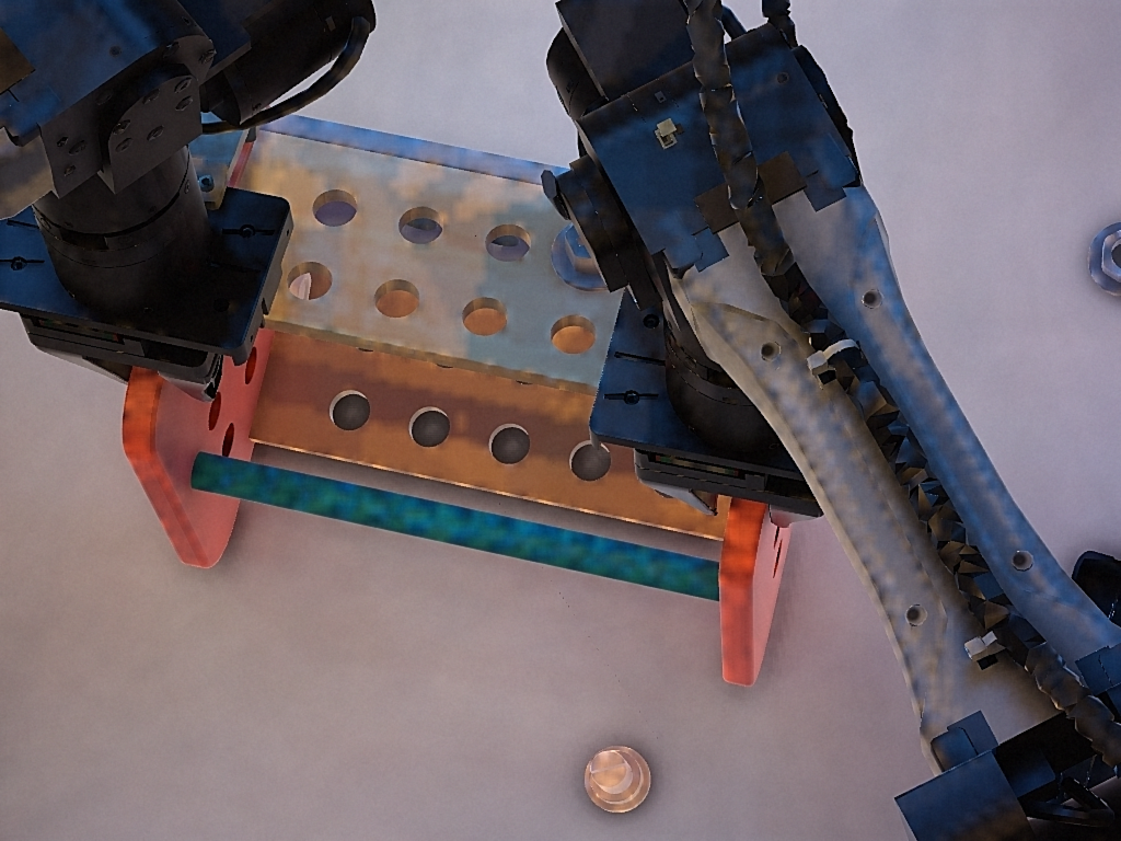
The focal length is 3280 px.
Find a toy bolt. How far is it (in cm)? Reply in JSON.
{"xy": [624, 767], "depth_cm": 130.7}
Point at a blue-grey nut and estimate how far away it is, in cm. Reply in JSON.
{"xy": [1112, 278], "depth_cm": 137.5}
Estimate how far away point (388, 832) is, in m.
1.362
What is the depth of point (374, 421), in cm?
138.1
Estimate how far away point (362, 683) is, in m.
1.376
